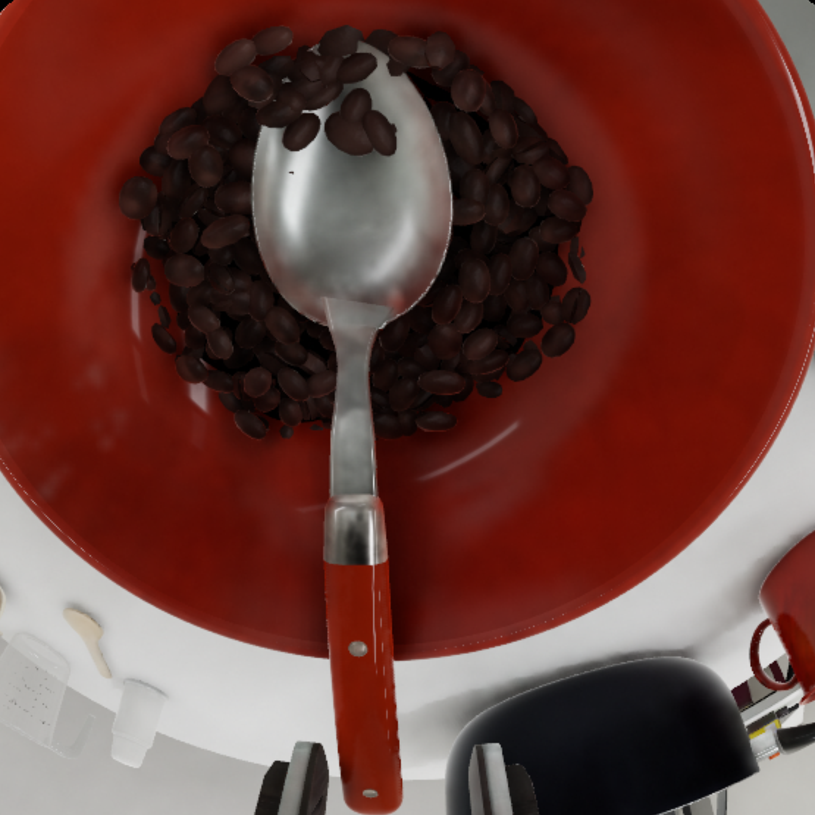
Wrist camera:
The side of the gripper that the black pot at (x=633, y=743) is on is the right.
The side of the gripper that the loose coffee beans at (x=473, y=91) is on is the right.
The side of the gripper that the spot at pixel (x=516, y=673) is on is the right.
The side of the gripper that the spot at pixel (x=21, y=580) is on is the left.
Distance from the fingertips to the red handled spoon at (x=353, y=248): 0.127 metres.
